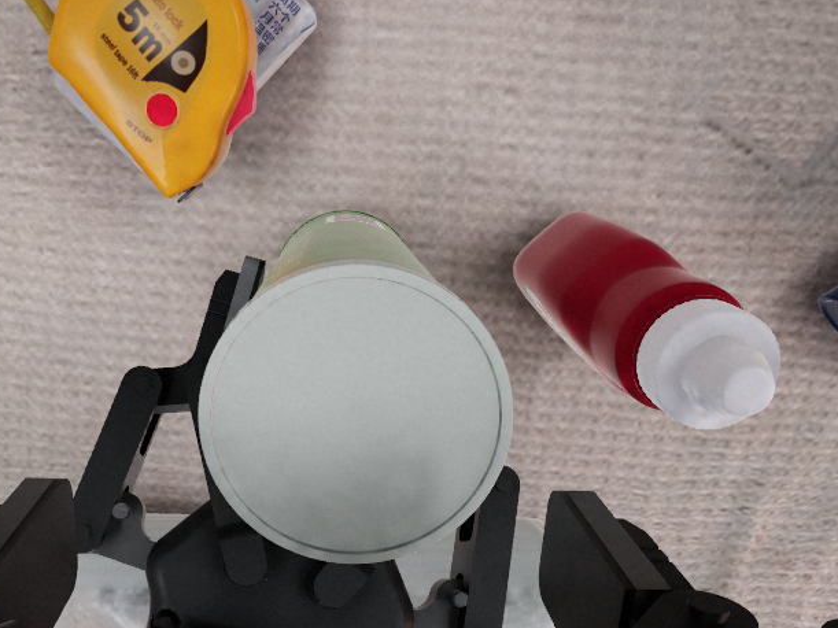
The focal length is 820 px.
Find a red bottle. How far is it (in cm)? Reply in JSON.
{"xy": [620, 272], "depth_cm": 28.2}
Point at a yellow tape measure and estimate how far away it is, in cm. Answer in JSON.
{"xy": [185, 103], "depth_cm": 28.4}
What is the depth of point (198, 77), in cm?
28.2
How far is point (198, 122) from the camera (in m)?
0.287
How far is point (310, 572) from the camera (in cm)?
24.7
